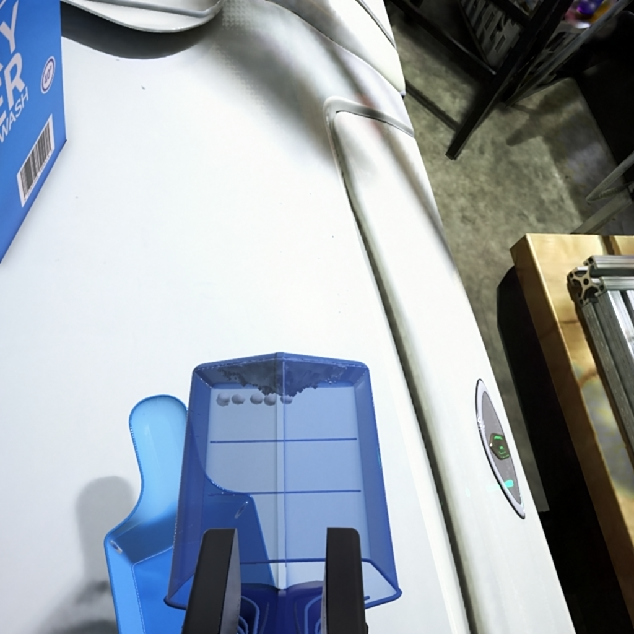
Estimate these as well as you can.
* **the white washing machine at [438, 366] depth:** 399 millimetres
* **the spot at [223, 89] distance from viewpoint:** 404 millimetres
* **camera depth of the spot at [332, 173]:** 411 millimetres
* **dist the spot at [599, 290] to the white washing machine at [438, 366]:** 256 millimetres
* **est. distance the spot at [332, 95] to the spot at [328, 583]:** 408 millimetres
